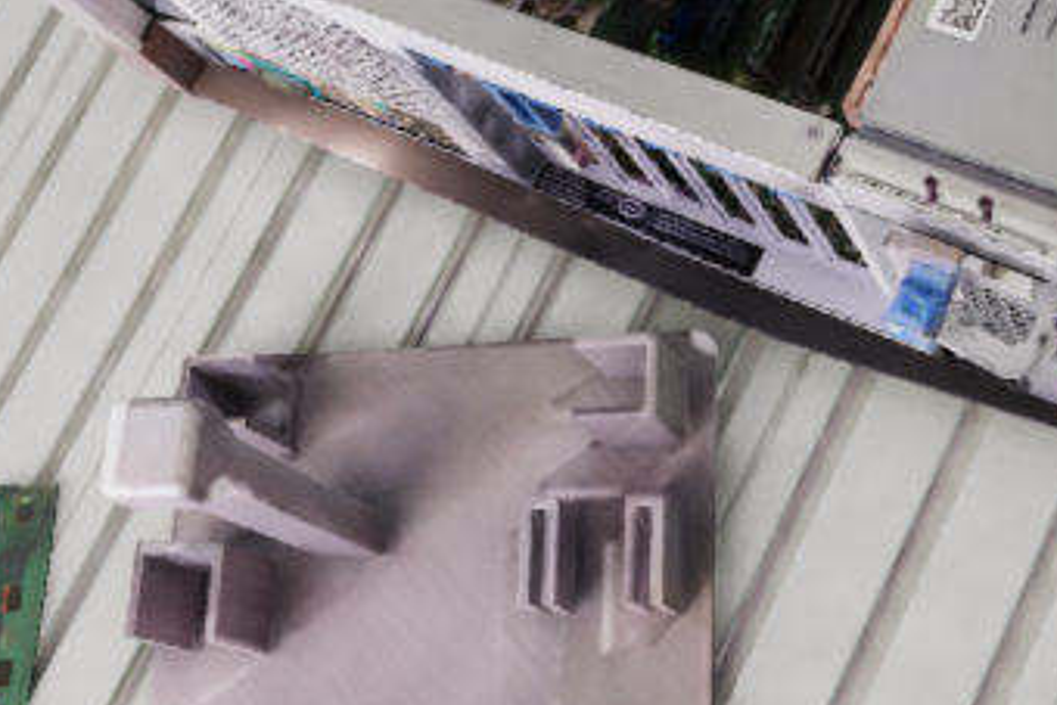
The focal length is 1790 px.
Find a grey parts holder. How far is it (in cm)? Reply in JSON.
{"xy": [287, 632], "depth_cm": 64.2}
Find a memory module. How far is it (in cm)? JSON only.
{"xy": [4, 600], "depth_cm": 69.5}
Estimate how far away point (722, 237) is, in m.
0.621
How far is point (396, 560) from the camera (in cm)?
63.8
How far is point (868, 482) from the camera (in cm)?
59.4
